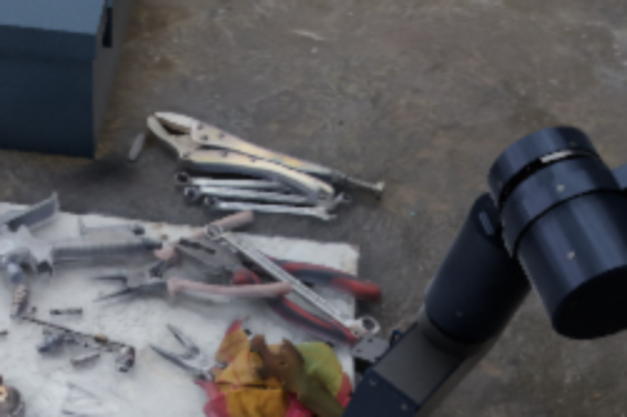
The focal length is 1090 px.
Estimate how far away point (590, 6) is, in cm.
135.1
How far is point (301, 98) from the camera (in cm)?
121.0
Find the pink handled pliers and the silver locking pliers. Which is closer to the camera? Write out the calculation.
Pink handled pliers: at (141, 278), depth: about 100.5 cm
Silver locking pliers: at (208, 148), depth: about 113.0 cm
Compare the depths: 100.5 < 113.0
Closer to the camera: pink handled pliers
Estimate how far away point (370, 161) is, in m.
1.148
